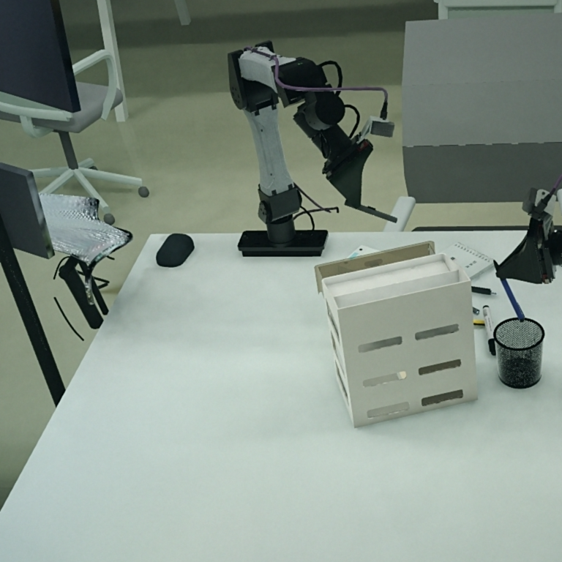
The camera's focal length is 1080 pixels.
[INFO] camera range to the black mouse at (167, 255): 2.44 meters
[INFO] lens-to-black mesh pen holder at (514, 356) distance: 1.91 meters
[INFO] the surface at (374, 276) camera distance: 1.93 meters
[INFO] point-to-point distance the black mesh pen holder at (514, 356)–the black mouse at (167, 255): 0.88 meters
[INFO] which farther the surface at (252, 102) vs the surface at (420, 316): the surface at (252, 102)
